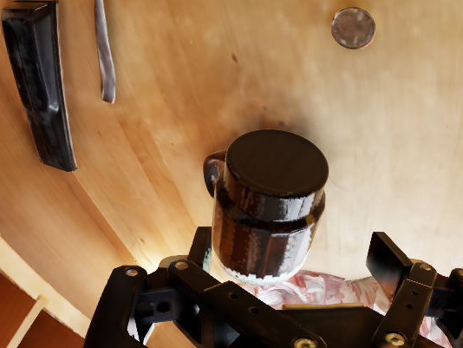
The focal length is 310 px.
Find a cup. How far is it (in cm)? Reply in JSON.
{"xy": [251, 204], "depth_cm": 16.5}
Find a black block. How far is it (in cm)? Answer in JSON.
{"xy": [33, 52], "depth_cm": 19.1}
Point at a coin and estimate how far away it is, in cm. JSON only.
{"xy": [348, 22], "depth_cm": 13.0}
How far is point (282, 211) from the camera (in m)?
0.163
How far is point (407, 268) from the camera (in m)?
0.121
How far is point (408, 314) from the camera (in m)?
0.080
